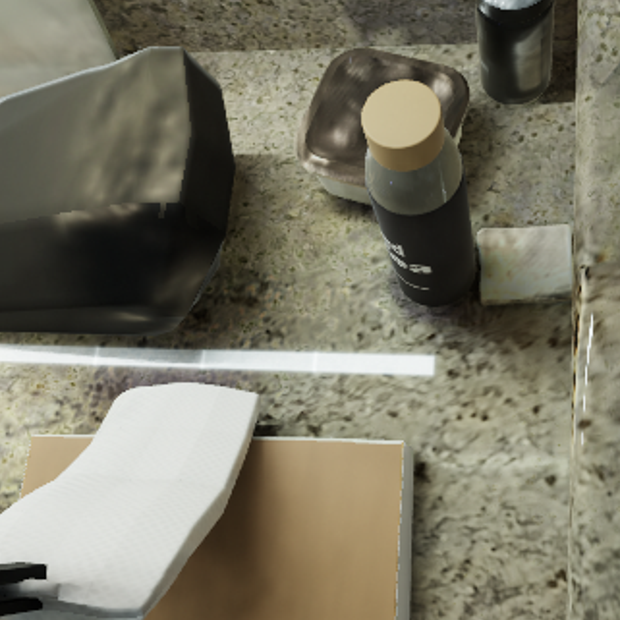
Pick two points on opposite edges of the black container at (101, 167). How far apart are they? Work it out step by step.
True size ≈ 22.4 cm
Opposite edges: (71, 73), (71, 334)
Size in pixels = 334 − 73 = 261 px
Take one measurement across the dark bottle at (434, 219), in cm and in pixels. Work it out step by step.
True size ≈ 6.7 cm
Opposite edges: (382, 234), (469, 210)
Size in pixels = √((469 − 382)² + (234 − 210)²) = 90 px
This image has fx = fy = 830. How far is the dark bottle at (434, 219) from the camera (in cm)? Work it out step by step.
Depth = focal length × true size / size in pixels = 830 × 6.7 / 90 = 61.8 cm
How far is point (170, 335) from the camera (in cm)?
75.4
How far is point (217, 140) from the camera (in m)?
0.66
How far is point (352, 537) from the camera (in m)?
0.63
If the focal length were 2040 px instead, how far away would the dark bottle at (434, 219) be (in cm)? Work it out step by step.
Depth = focal length × true size / size in pixels = 2040 × 6.7 / 90 = 151.9 cm
